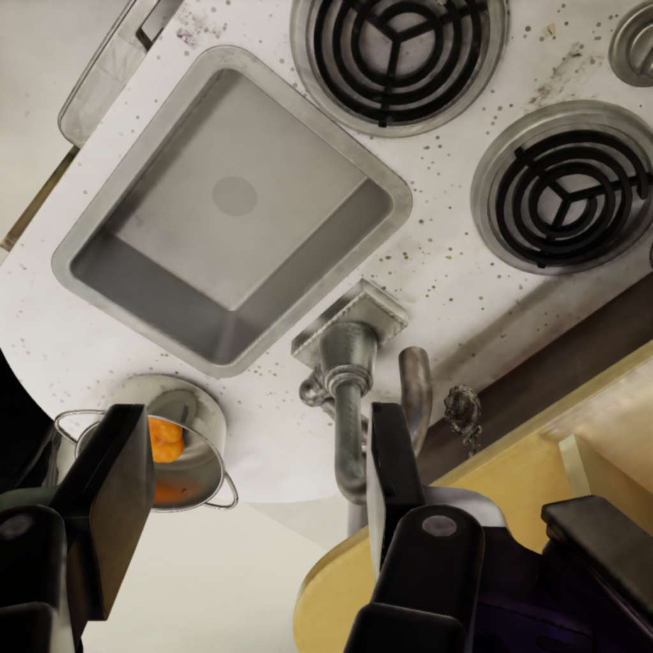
the tap spout at [352, 423] ↔ the hanging utensil at [462, 423] distance: 9.8 cm.
depth reading for the tap spout at [352, 423]: 51.7 cm.
z offset the hanging utensil at [462, 423] from the point at [561, 123]: 8.0 cm.
the point at [460, 361] depth value: 63.1 cm.
camera-to-point at [566, 547] distance: 9.2 cm.
camera depth of the point at [124, 118]: 50.8 cm.
closer to viewer the point at [324, 518] vs the point at [176, 342]: The point at [176, 342].
estimated 3D distance, the point at [460, 361] to the point at [324, 518]: 114.9 cm.
